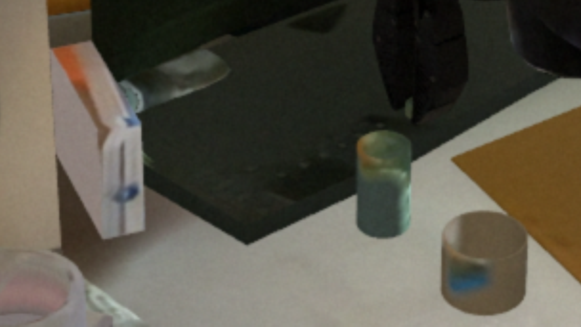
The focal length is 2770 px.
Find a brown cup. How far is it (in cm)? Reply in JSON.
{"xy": [478, 270], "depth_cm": 183.8}
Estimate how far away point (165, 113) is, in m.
2.03
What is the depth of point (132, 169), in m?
1.91
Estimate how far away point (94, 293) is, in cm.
185.2
